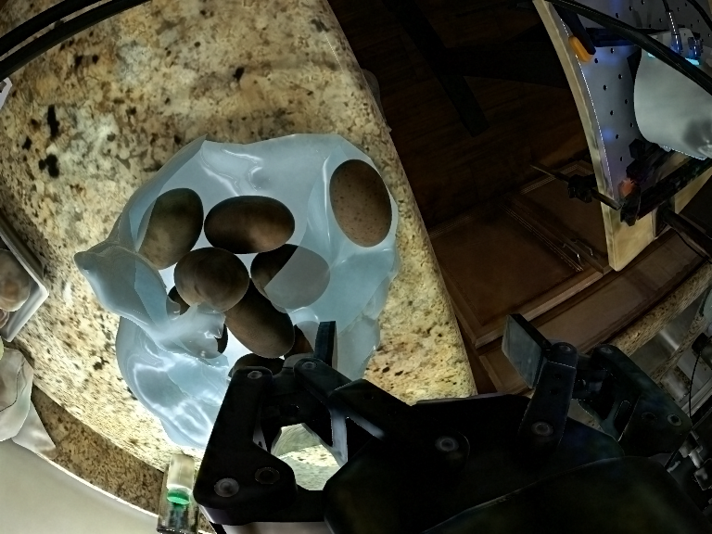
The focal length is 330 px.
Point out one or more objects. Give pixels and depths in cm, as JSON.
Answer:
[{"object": "brown potato", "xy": [209, 282], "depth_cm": 20.8}, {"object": "white bottle", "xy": [183, 482], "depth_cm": 42.0}]

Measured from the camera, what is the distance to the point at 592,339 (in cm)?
60.5

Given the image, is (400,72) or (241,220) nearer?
(241,220)

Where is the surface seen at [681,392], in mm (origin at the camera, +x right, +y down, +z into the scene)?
(1188, 458, 701)

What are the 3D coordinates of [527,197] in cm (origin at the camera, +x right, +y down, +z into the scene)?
(66.1, -26.9, 111.9)

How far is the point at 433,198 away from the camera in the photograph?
1.290 meters

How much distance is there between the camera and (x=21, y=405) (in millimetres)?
266

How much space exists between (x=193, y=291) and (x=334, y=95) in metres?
0.176

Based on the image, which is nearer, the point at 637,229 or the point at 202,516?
the point at 637,229

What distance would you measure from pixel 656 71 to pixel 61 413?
1.013 metres

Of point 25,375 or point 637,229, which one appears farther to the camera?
point 637,229

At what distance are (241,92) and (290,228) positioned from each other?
0.111m

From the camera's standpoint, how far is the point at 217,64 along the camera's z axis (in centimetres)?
19.2

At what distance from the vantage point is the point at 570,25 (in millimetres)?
227

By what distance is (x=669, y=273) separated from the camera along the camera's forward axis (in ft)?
1.927

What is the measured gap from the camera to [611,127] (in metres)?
0.315

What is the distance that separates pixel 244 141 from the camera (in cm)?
22.8

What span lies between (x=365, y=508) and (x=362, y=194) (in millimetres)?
201
